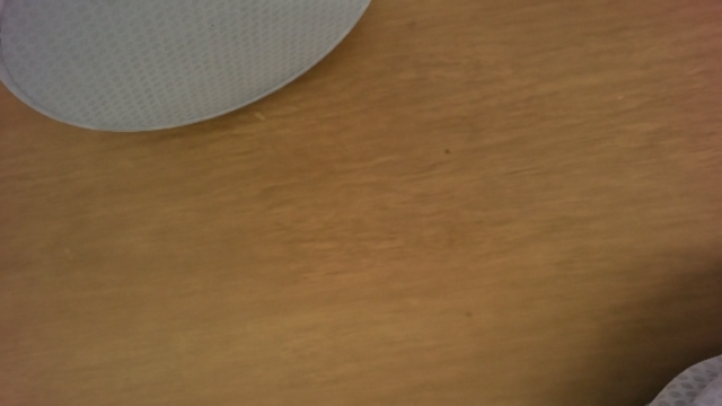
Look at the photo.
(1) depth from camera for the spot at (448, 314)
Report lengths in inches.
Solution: Estimated at 10.2 inches.
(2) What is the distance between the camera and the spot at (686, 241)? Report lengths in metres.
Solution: The depth is 0.251 metres.
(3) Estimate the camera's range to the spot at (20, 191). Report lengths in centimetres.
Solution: 30.8 centimetres or so.
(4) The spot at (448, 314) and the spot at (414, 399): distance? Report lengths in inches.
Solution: They're about 1.6 inches apart.
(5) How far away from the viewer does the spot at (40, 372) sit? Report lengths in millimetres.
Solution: 284 millimetres, roughly.
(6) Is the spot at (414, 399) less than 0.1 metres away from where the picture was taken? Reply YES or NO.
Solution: NO
